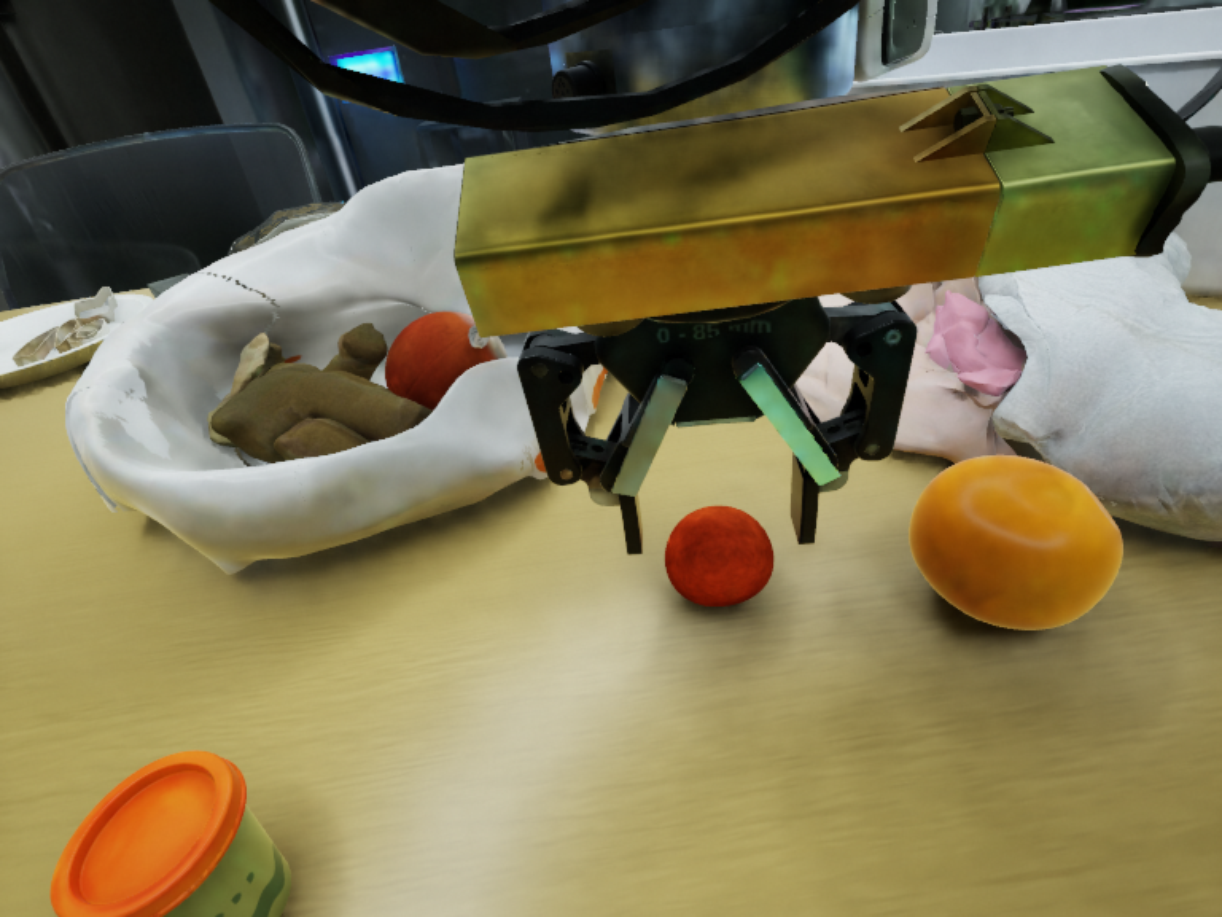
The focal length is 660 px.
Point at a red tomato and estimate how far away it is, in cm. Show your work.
Position in the image: (732, 570)
Endpoints: (665, 556), (772, 556)
Apparent size = 772 − 665 = 107 px
Real size ≈ 4.8 cm
Depth = focal length × real size / apparent size = 660 × 4.8 / 107 = 29.6 cm
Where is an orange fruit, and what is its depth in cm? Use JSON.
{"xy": [1039, 554], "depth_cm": 24.4}
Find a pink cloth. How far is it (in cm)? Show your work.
Position in the image: (968, 339)
Endpoints: (955, 372), (993, 320)
Apparent size = √((993 − 955)² + (372 − 320)²) = 64 px
Real size ≈ 3.6 cm
Depth = focal length × real size / apparent size = 660 × 3.6 / 64 = 37.1 cm
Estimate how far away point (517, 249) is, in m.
0.127
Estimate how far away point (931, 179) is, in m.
0.123
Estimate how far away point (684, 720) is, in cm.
26.4
